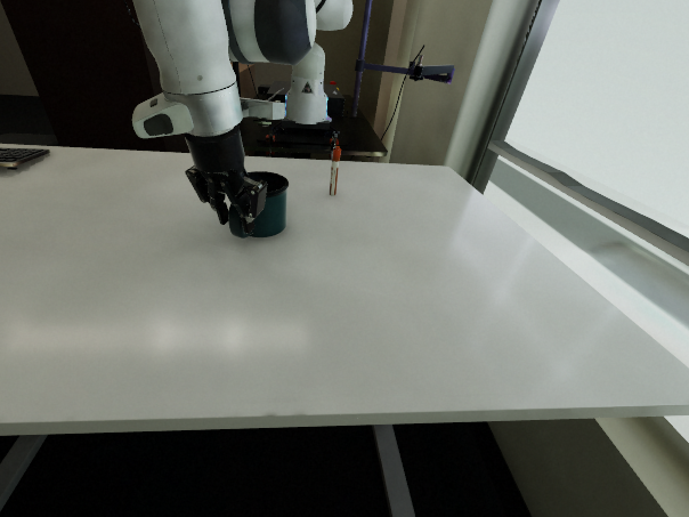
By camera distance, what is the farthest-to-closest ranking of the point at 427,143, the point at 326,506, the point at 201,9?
the point at 427,143, the point at 326,506, the point at 201,9

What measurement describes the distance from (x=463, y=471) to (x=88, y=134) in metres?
2.326

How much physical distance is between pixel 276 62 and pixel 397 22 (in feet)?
6.070

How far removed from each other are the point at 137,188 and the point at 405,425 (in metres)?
1.167

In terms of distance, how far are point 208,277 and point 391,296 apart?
0.939ft

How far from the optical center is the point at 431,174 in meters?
0.932

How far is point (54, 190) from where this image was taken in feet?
2.015

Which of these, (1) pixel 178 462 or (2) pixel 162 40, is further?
(1) pixel 178 462

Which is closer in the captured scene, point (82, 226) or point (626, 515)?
point (82, 226)

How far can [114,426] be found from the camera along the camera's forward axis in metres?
0.292

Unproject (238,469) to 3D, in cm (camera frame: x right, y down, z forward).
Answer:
(-34.5, 66.9, 98.7)

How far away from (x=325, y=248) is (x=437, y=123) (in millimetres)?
1157

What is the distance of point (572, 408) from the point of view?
0.370 meters

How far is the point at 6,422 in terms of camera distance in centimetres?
26.9

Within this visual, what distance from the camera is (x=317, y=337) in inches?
15.61

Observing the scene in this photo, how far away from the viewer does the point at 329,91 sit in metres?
1.463

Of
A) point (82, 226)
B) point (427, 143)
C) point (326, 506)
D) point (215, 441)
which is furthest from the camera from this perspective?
point (427, 143)

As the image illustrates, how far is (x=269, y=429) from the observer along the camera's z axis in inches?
43.00

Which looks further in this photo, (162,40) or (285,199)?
(285,199)

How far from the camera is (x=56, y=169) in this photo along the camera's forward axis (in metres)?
0.696

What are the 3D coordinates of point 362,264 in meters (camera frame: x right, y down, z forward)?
(0.027, 0.007, 0.531)

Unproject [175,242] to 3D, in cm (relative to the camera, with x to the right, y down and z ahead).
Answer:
(-30.8, -3.0, 51.6)

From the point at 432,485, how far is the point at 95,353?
109.0cm
